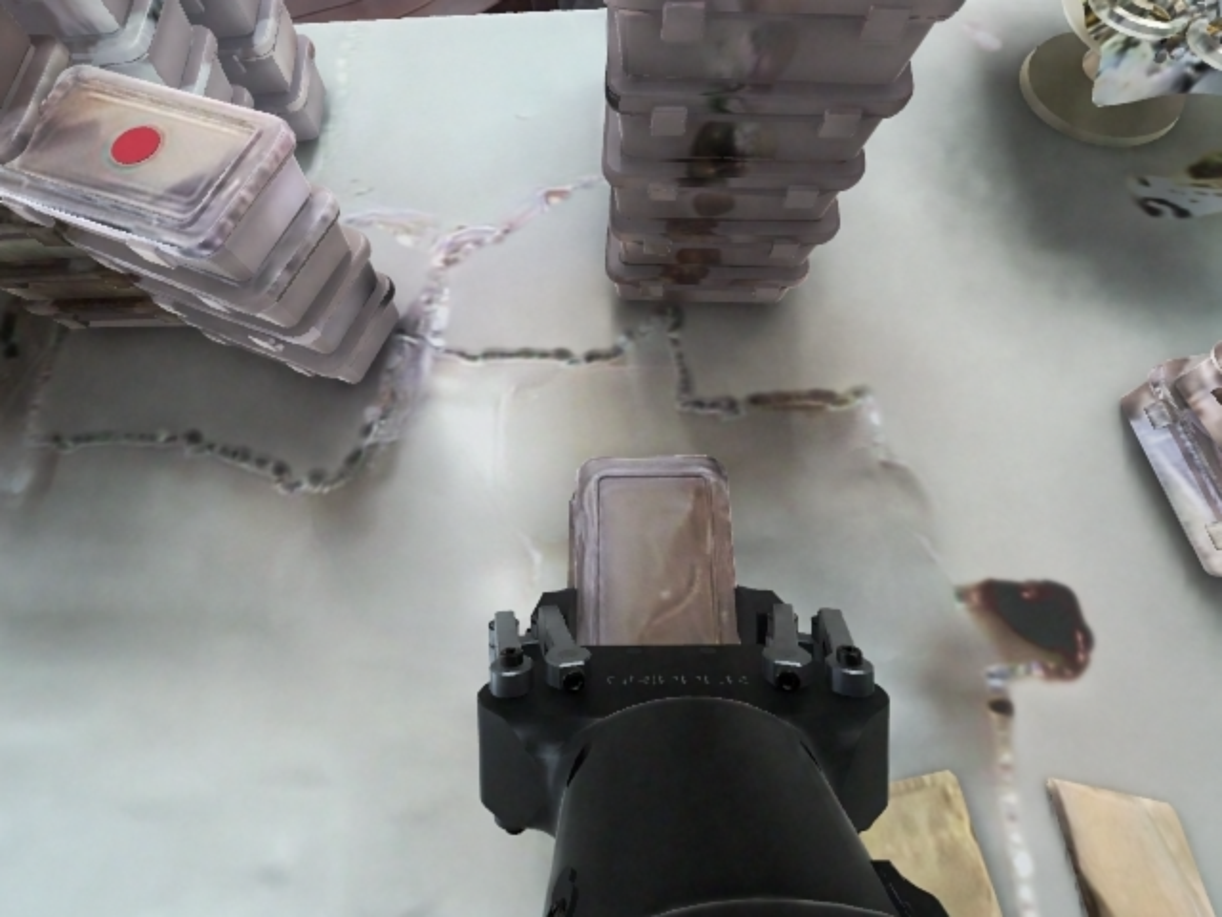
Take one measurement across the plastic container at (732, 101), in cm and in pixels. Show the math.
True span ≈ 10.6 cm
Opposite edges: (605, 80), (878, 127)
Apparent span = √((878 - 605)² + (127 - 80)²) = 277 px
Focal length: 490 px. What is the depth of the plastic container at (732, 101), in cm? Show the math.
Distance from the camera = focal length · true span / apparent span = 490 · 10.6 / 277 = 18.8 cm
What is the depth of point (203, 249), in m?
0.179
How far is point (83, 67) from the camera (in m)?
0.206
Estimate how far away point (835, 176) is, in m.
0.208
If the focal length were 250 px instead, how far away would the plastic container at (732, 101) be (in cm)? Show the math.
Distance from the camera = focal length · true span / apparent span = 250 · 10.6 / 277 = 9.6 cm
